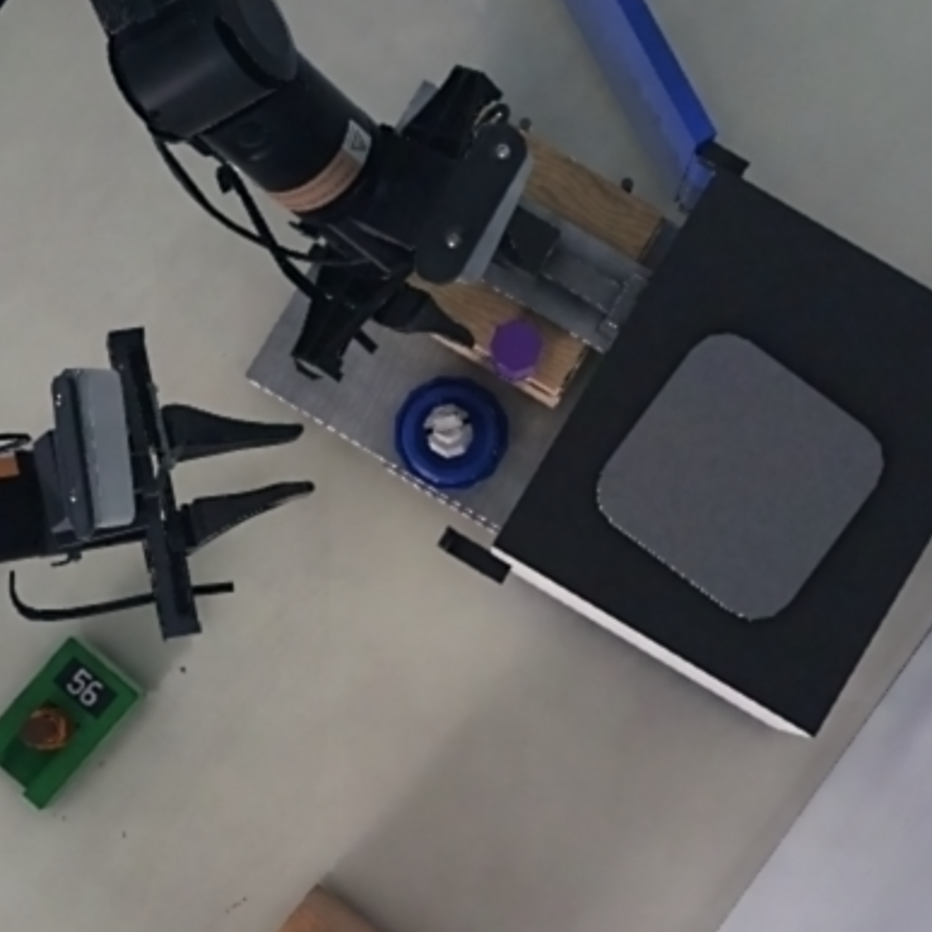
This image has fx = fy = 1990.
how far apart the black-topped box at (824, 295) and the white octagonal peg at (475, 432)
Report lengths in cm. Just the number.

22.2

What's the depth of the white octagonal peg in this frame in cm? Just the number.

116.5

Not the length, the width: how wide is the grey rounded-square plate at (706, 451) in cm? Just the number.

12.1

